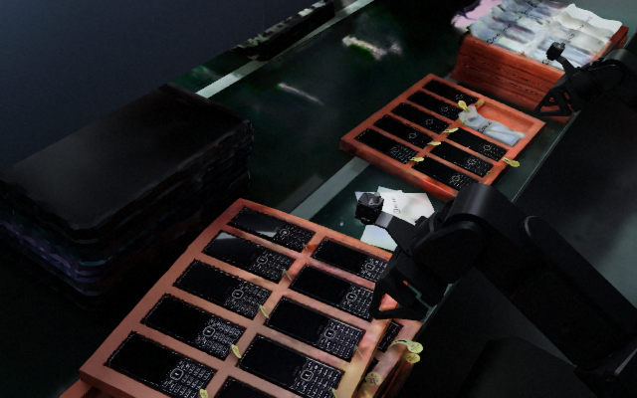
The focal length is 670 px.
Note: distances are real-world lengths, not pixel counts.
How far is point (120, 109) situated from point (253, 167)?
12.16 inches

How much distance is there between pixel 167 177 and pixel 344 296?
33.4cm

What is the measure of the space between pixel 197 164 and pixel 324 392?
1.446 ft

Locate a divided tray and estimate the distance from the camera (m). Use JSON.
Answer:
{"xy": [492, 106], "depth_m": 1.650}

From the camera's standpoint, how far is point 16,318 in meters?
1.048

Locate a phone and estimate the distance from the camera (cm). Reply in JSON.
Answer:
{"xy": [193, 334], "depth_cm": 89.7}

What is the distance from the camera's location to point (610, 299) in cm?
67.3

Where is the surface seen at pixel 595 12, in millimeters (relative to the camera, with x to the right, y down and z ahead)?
(922, -621, 2226)

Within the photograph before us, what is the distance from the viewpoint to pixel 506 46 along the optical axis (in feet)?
5.457

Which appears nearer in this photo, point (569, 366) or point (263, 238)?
point (263, 238)

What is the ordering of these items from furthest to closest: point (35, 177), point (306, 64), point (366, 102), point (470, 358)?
point (470, 358)
point (306, 64)
point (366, 102)
point (35, 177)

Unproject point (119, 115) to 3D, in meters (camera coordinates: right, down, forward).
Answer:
(-0.354, -0.148, 1.193)

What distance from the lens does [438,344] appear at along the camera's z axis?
204.1 centimetres

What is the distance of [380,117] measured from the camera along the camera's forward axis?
1546mm

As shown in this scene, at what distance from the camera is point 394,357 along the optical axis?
3.069 ft

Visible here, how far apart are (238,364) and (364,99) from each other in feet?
3.063

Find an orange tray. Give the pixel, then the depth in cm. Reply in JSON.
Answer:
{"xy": [118, 386], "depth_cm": 82.8}

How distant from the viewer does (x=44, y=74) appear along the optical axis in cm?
45.7

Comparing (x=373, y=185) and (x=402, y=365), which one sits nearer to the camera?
(x=402, y=365)

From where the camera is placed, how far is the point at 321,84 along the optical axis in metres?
1.693
